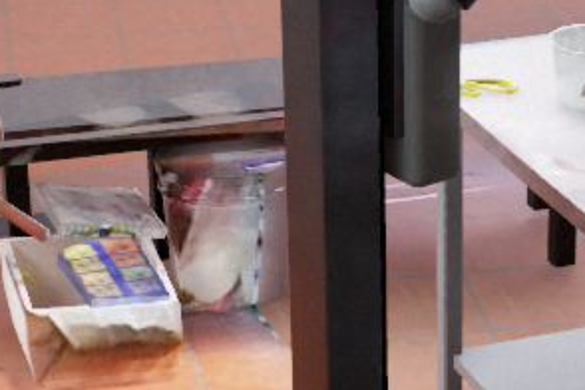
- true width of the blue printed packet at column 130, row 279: 0.17 m
